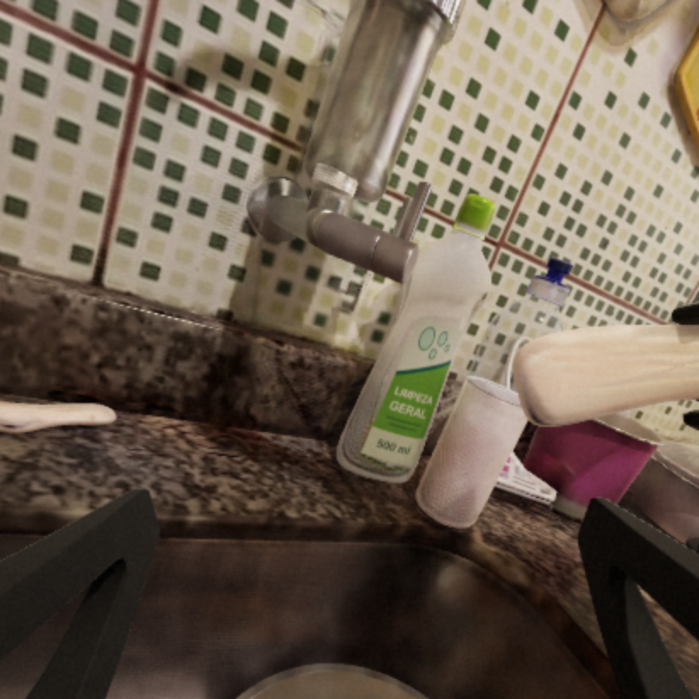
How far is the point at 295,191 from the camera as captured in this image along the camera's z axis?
373 millimetres

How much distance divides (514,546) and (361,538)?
0.436 ft

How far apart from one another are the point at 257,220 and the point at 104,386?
16.6 cm

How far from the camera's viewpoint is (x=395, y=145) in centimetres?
30.9

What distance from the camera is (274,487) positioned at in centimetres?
33.7

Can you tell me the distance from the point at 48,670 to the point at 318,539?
0.25m

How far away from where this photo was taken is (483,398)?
337 millimetres

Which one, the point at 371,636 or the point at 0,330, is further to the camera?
the point at 371,636

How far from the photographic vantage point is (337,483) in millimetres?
371

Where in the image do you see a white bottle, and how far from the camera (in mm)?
(458, 281), 360 mm

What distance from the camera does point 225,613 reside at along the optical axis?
31.0cm

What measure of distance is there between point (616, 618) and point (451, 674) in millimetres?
346

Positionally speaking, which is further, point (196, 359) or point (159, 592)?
point (196, 359)

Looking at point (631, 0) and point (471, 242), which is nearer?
point (471, 242)

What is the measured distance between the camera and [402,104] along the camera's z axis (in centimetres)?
29.9

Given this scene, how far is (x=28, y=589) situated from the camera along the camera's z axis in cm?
7.0

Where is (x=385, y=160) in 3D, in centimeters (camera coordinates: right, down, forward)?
(2.5, -11.5, 30.8)

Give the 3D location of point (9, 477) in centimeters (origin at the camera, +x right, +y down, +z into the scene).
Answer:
(-17.9, 7.0, 26.5)
